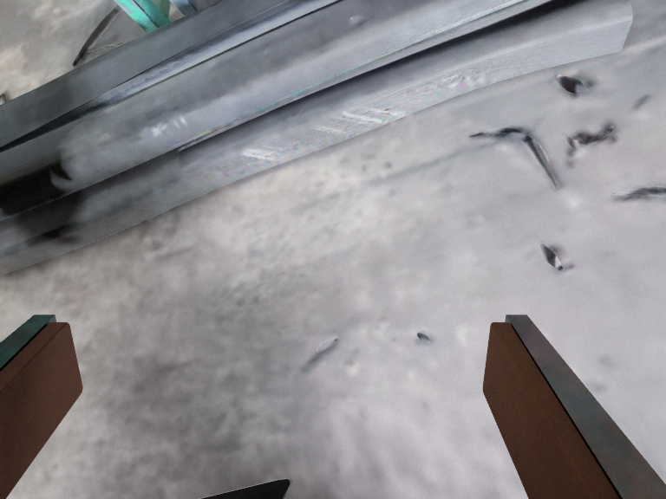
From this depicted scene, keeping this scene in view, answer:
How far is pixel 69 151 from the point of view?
3.340 ft

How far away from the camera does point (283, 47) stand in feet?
2.999

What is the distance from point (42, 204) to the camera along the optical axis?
1096 mm

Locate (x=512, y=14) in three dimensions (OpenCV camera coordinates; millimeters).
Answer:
(308, -404, 900)

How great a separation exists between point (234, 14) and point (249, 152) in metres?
0.248

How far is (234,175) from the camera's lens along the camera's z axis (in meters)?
1.076

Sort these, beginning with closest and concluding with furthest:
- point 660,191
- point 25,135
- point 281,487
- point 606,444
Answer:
point 606,444, point 281,487, point 660,191, point 25,135

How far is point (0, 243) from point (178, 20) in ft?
2.020

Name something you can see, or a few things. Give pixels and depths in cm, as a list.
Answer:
- dark scrap strips (538, 152): 93.0 cm

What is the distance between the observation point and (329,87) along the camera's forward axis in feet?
3.158

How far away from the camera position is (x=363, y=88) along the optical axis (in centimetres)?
94.2

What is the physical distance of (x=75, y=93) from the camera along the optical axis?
1036 mm

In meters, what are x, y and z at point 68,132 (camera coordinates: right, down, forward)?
(-0.518, -0.230, 1.027)

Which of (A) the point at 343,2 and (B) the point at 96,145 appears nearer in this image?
(A) the point at 343,2

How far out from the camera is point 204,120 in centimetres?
97.8

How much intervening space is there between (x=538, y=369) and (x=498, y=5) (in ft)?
3.084

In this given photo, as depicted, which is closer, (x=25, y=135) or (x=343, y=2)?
(x=343, y=2)

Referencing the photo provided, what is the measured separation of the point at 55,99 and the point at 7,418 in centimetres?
114.7
